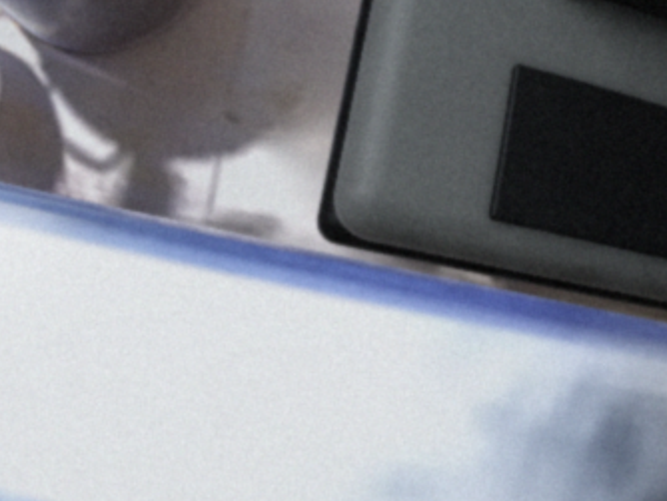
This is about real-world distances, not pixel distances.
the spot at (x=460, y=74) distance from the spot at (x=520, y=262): 18.4 centimetres
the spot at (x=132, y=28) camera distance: 75.3 centimetres
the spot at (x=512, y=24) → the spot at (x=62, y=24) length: 44.8 centimetres
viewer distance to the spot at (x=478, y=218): 65.5 centimetres
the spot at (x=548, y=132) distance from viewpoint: 65.4 centimetres
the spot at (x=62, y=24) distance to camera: 68.8 centimetres
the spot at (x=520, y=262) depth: 67.6 centimetres
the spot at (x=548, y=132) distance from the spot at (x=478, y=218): 10.5 centimetres
